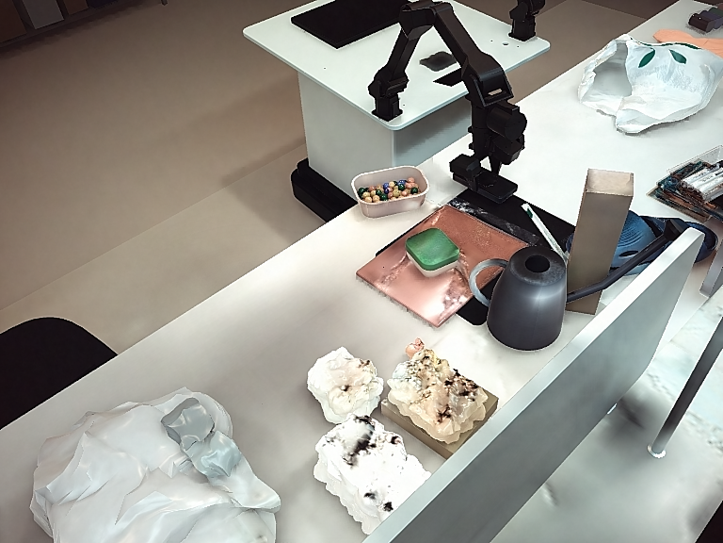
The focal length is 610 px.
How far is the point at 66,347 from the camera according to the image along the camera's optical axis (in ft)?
5.09

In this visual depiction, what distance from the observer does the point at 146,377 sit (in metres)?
1.13

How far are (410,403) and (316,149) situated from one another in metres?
1.61

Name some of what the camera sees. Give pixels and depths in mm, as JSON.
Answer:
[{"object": "watering can", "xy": [533, 276], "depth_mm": 1019}, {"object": "white plastic bag", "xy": [674, 92], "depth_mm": 1577}, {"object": "cardboard box", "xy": [588, 246], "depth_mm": 1052}]

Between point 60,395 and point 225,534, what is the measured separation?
47.6 cm

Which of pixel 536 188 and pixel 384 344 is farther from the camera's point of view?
pixel 536 188

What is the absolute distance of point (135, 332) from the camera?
2.20 m

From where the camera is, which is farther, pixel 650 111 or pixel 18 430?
pixel 650 111

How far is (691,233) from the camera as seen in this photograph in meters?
0.82

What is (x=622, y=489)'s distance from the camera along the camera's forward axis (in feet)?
3.05

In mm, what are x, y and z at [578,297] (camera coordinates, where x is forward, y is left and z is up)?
(1099, -388, -46)

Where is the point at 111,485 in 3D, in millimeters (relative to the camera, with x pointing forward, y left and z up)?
(840, 342, -293)

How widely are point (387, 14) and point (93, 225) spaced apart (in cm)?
151.2

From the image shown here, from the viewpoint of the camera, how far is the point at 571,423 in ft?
2.78

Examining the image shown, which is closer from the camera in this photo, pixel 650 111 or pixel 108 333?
pixel 650 111

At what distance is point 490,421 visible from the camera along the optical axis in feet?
2.10

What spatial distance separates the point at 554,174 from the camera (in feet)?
4.85

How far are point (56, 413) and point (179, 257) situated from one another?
1.42 m
